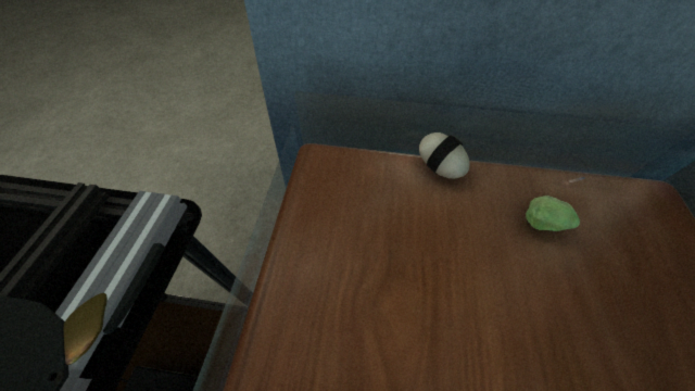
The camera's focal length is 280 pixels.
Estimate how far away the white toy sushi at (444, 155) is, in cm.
26.2
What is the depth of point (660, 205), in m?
0.273
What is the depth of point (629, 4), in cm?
25.0
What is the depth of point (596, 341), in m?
0.205
